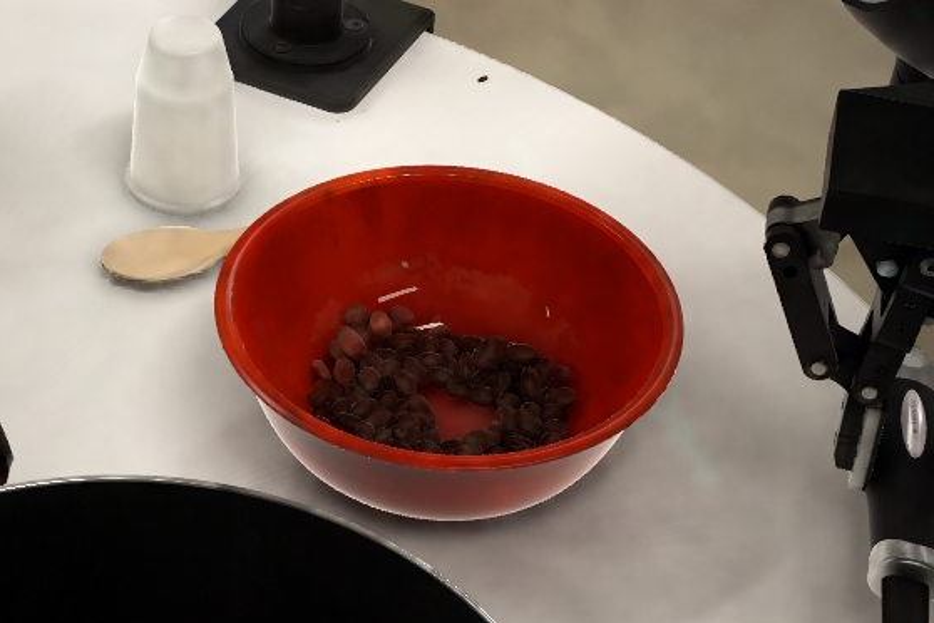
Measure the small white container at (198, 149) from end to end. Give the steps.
True size: about 7.9 cm
Edge pixels: (184, 15), (184, 216)
Size in the image = 216 - 15 = 201 px
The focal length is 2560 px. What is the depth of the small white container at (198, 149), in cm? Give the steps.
Distance = focal length * true size / size in the image = 2560 * 7.9 / 201 = 100.6 cm
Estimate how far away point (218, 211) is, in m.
1.009
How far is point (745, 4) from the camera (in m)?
2.473
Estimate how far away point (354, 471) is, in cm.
84.8
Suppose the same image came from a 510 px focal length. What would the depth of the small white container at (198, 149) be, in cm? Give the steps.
Distance = focal length * true size / size in the image = 510 * 7.9 / 201 = 20.0 cm
